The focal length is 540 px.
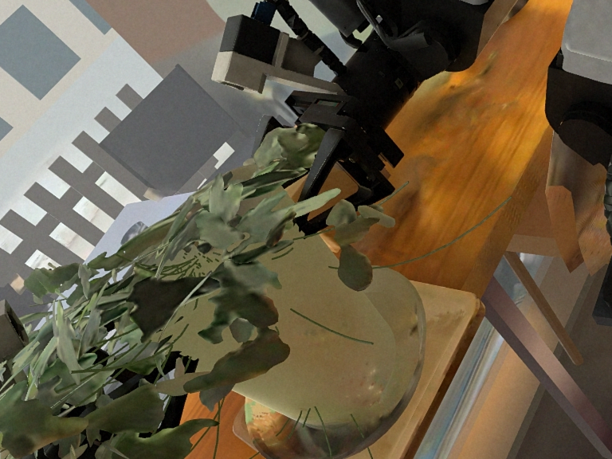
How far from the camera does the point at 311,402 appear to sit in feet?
1.356

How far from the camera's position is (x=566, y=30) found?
0.973 ft

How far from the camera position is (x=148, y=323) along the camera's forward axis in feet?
1.019

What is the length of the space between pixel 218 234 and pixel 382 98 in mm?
182

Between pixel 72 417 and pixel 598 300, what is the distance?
341mm

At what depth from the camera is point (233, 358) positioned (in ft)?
0.897

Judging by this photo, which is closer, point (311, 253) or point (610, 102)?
point (610, 102)

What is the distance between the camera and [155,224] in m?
0.440

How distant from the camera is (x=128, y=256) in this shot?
1.372 feet

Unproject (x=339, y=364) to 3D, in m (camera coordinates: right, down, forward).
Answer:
(0.025, 0.101, 0.403)

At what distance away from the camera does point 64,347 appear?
277 mm

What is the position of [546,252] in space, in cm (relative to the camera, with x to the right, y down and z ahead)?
(36.3, 3.4, 80.0)

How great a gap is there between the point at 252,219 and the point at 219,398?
0.328ft

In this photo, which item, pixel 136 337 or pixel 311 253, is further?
pixel 311 253

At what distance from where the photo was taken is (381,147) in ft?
1.271

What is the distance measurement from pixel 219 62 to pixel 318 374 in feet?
0.761

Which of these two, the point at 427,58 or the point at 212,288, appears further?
the point at 427,58
